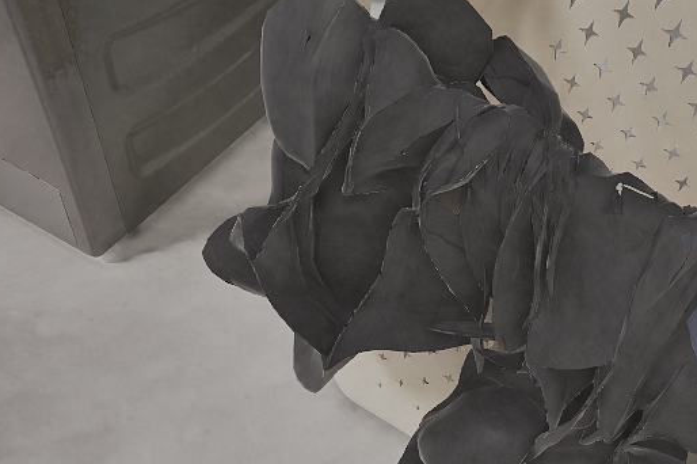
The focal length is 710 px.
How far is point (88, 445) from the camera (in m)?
0.567
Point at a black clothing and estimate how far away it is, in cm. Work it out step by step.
Position in the image: (334, 217)
Endpoints: (336, 374), (373, 17)
Size in the image = √((373 - 336)² + (374 - 17)²) = 359 px
True size ≈ 16.2 cm
Depth = focal length · true size / size in the image = 710 · 16.2 / 359 = 32.0 cm
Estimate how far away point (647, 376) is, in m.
0.318
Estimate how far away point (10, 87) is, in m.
0.524
